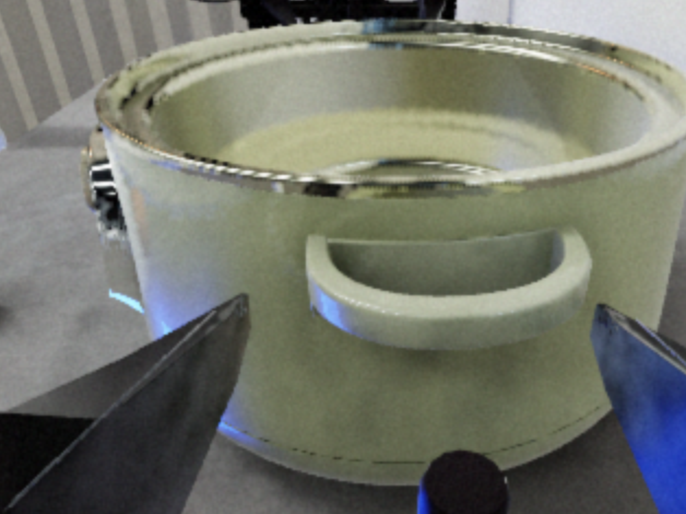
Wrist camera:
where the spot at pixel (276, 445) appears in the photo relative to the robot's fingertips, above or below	below
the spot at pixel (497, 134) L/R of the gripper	right
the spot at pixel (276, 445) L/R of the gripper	left
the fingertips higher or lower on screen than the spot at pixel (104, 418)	higher
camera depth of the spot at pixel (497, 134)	34 centimetres
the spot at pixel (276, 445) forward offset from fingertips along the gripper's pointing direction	2 centimetres
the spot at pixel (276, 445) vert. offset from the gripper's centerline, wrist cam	down 7 centimetres
